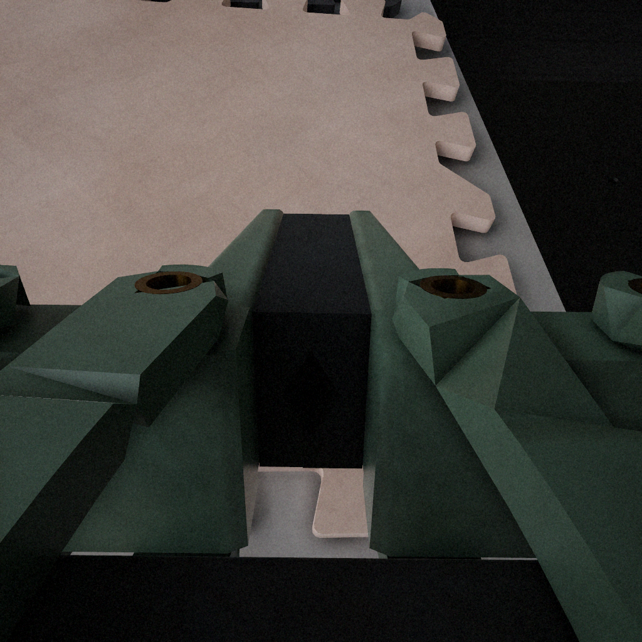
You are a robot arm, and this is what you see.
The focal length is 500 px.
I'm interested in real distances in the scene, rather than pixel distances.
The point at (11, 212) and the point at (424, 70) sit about 21 cm from each other.
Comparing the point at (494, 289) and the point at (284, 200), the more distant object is the point at (284, 200).
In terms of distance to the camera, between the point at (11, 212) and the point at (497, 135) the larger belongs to the point at (497, 135).
